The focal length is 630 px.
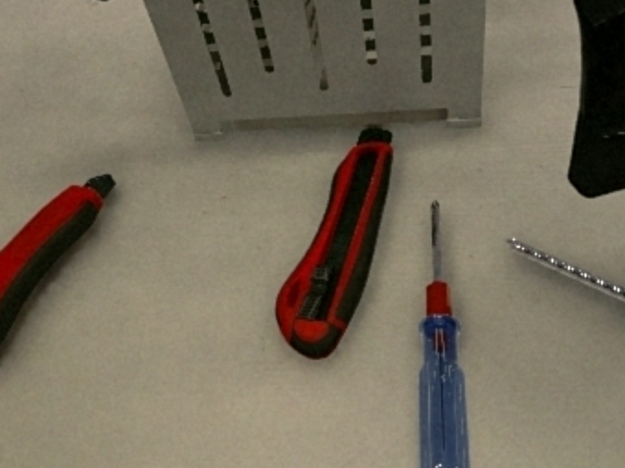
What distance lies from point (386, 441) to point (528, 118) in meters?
0.233

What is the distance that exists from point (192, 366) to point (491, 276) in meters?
0.161

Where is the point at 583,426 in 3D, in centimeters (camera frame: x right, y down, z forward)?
(11.6, 8.3, 26.5)

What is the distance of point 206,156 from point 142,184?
4.6cm

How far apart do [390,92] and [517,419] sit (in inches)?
8.37

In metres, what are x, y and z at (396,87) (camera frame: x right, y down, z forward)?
(0.051, -0.088, 0.393)

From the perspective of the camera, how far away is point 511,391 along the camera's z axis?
11.07 inches

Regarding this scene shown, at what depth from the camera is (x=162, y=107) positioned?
0.482 meters

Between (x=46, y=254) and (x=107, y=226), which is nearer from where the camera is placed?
(x=46, y=254)

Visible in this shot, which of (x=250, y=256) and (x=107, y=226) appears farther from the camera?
(x=107, y=226)

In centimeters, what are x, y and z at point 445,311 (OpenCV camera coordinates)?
(6.3, 3.7, 29.8)

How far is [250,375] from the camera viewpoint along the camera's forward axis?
310 millimetres

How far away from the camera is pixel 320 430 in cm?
28.4

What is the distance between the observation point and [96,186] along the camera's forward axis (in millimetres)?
415

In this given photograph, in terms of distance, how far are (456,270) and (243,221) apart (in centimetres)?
13.1

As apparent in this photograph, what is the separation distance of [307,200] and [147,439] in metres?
0.168

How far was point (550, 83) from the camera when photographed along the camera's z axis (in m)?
0.424

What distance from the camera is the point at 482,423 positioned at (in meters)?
0.273

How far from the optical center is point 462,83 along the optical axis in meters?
0.385

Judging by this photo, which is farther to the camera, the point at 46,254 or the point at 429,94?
the point at 429,94

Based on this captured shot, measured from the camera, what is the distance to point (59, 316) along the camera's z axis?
1.176 feet
